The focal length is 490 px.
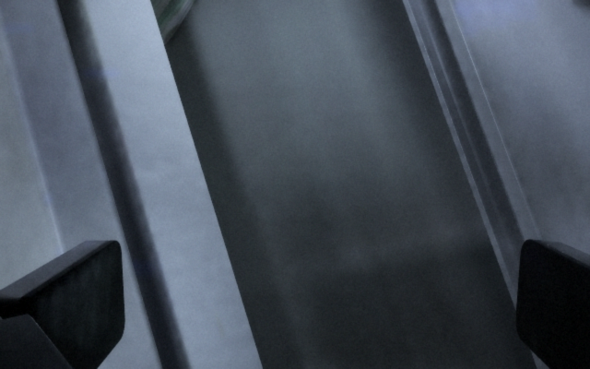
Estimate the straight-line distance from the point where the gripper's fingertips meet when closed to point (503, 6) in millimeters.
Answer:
116

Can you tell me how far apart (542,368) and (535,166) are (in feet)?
0.20

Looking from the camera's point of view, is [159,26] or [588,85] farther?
[159,26]

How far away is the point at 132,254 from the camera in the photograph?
0.948 ft

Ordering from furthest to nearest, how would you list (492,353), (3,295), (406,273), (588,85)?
1. (406,273)
2. (492,353)
3. (588,85)
4. (3,295)

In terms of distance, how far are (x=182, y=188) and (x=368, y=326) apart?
0.565ft

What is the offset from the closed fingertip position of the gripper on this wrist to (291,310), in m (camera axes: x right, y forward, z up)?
(-0.008, 0.315, -0.090)

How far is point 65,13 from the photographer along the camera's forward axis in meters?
0.30

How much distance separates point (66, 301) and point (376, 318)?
0.31 meters

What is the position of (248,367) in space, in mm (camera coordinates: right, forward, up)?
(-30, 316, -117)

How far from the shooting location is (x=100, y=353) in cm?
9.4

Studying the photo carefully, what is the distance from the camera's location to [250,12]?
1.336 feet

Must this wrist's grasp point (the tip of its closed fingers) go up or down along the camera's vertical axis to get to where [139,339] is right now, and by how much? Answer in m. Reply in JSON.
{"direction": "down", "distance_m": 0.060}

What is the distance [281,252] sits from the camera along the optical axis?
1.413 ft

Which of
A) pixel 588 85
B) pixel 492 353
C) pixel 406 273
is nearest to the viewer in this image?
pixel 588 85

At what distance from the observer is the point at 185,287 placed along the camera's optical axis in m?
0.30

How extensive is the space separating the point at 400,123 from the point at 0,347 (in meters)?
0.30

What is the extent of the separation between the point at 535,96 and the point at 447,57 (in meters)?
0.03

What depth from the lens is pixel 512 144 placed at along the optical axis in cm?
14.5

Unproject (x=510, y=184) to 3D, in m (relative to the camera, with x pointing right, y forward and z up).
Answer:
(0.062, 0.143, 0.000)

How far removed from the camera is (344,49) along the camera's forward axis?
0.34m

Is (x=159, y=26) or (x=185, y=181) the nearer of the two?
(x=185, y=181)

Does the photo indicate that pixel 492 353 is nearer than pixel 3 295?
No

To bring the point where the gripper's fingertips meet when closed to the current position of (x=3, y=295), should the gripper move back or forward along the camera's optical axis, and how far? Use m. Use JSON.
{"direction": "back", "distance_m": 0.049}

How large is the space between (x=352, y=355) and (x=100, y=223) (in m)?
0.23

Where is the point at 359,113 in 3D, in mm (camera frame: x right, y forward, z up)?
(44, 342, 50)

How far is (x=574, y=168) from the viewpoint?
16.8cm
